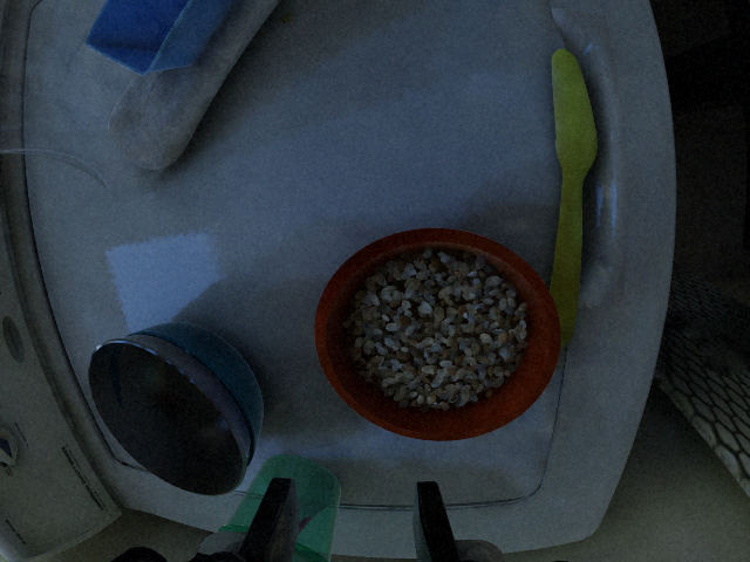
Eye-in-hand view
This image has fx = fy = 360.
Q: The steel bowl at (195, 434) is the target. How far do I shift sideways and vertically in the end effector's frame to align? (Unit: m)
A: Go 0.126 m left and 0.051 m down.
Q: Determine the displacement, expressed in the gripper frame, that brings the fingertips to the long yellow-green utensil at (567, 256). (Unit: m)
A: Shift 0.113 m right, 0.079 m up and 0.083 m forward.
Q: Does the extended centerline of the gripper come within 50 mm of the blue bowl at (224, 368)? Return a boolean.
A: false
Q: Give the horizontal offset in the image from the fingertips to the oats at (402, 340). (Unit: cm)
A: From here, 2.0 cm right.
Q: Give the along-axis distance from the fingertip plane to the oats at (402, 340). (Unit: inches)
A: About 2.9 in, forward only.
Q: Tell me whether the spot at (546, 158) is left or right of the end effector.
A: Hmm, right.
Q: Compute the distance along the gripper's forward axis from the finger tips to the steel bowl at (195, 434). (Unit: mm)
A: The steel bowl at (195, 434) is 118 mm ahead.
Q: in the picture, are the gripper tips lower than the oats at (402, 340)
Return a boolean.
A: True.
